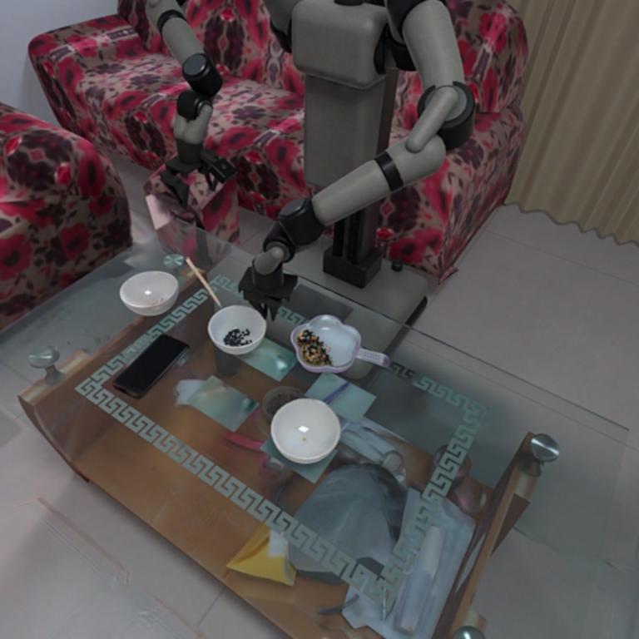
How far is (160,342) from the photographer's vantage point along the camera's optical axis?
102.2 centimetres

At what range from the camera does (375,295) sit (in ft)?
5.026

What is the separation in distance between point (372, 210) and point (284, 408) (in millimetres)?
750

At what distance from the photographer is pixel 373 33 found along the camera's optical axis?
913 millimetres

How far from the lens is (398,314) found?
4.883 ft

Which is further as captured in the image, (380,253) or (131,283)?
(380,253)

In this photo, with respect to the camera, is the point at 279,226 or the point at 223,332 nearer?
the point at 279,226

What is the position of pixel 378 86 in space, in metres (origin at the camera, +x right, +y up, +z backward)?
(0.126, 0.500, -1.040)

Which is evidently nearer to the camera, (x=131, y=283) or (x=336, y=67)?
(x=336, y=67)

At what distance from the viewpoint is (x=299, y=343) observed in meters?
1.020

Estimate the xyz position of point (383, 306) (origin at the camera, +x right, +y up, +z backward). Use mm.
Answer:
(197, 40, -1499)

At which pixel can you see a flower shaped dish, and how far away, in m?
(343,335), 1.065 m

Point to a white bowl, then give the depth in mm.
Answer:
(323,422), 888 mm

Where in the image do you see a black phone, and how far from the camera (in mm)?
[136, 386], 940 mm

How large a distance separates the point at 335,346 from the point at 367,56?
0.582 m

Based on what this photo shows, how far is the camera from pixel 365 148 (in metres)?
1.115

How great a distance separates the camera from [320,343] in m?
1.033

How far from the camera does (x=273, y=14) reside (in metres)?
1.012

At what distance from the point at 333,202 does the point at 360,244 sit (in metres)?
0.693

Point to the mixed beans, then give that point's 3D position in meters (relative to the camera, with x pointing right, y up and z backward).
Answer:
(307, 359), at (-0.025, -0.082, -1.007)

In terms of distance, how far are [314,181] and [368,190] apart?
1.649 feet
